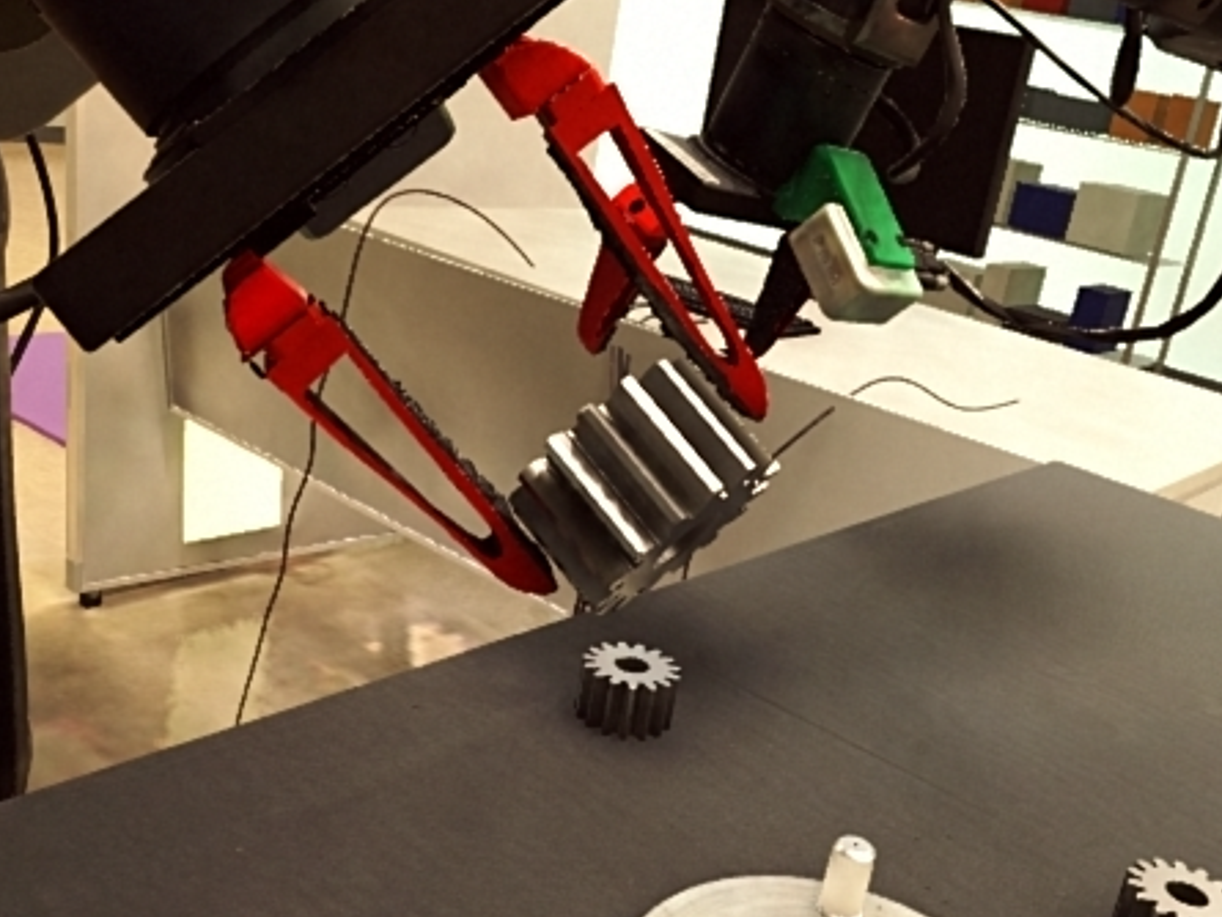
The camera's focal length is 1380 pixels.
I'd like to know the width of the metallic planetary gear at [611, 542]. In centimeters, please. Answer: Roughly 4.1 centimetres.
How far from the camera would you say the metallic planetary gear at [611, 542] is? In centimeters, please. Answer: Roughly 23.6 centimetres.
